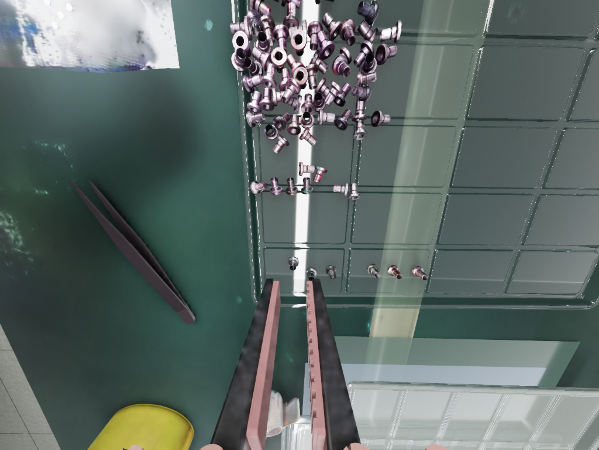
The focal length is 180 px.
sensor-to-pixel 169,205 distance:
14 centimeters
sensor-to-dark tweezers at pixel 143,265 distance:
14 centimeters
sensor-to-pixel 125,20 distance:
11 centimeters
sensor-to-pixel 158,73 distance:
12 centimeters
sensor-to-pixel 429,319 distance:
17 centimeters
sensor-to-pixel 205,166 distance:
13 centimeters
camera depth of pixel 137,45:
11 centimeters
